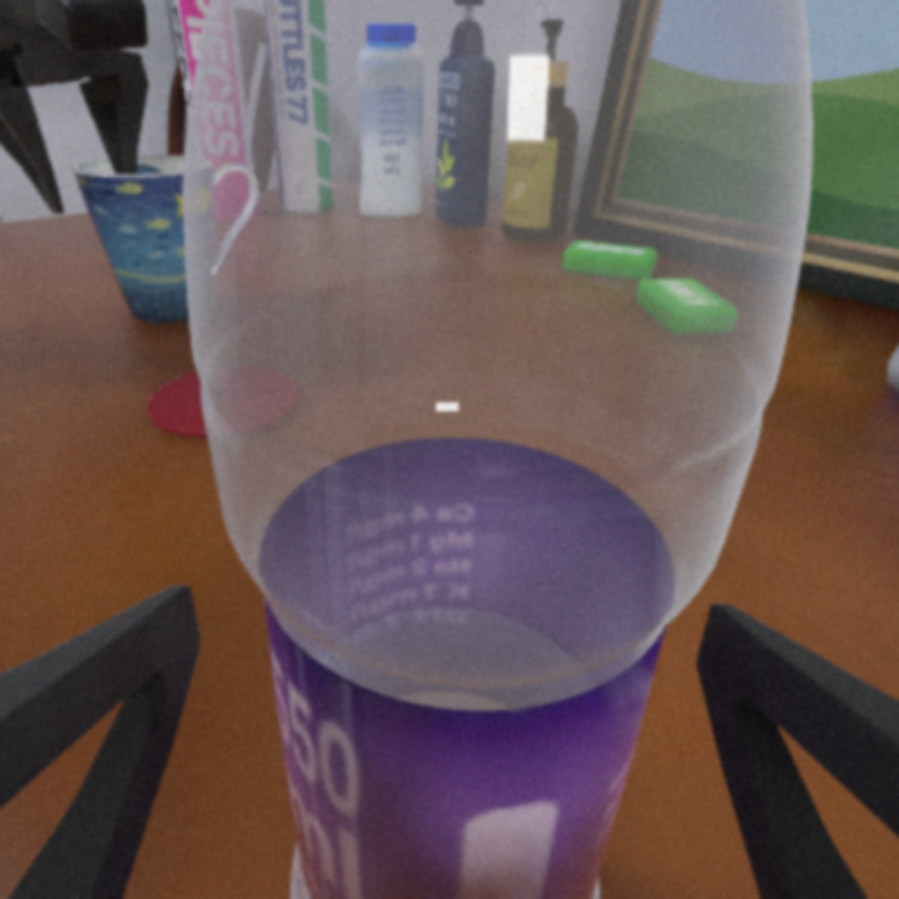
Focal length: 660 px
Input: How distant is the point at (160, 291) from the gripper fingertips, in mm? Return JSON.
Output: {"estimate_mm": 435}
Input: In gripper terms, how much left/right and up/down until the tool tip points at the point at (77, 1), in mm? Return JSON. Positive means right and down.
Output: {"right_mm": -186, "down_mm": -128}
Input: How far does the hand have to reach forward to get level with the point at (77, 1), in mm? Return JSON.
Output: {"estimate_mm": 290}
